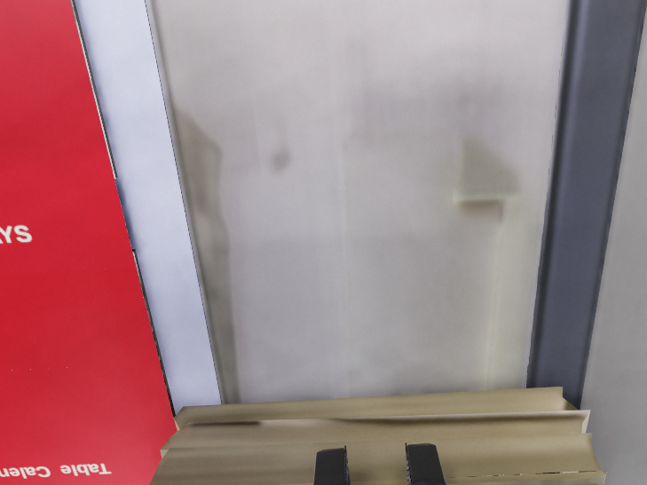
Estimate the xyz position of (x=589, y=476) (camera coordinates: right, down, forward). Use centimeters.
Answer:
(9.2, 8.1, 19.8)

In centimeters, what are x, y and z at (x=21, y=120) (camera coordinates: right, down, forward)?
(-9.4, -3.8, 19.6)

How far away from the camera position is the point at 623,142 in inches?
7.73

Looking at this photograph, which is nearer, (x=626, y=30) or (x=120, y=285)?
(x=626, y=30)

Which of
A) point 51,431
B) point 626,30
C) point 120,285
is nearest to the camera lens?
point 626,30

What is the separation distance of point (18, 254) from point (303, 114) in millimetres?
112

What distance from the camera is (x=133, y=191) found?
8.24 inches

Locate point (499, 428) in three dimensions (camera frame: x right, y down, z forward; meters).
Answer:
(0.067, 0.072, 0.222)

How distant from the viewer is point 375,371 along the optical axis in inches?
9.48

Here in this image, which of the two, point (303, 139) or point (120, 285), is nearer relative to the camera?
point (303, 139)

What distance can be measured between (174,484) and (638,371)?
0.185 m

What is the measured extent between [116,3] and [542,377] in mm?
205

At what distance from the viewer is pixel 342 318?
0.230 m

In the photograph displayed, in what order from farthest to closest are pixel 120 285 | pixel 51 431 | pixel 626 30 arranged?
pixel 51 431, pixel 120 285, pixel 626 30

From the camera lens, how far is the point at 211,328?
0.234 m

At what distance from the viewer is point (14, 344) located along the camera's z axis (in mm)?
234

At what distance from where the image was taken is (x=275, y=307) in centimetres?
22.9

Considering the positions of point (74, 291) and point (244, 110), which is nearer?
point (244, 110)

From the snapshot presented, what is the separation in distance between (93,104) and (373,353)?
0.439 feet

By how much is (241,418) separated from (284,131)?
0.116 meters

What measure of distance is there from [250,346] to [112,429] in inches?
2.81

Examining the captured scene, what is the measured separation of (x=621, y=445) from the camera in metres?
0.251

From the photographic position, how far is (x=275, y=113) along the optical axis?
19.7 centimetres
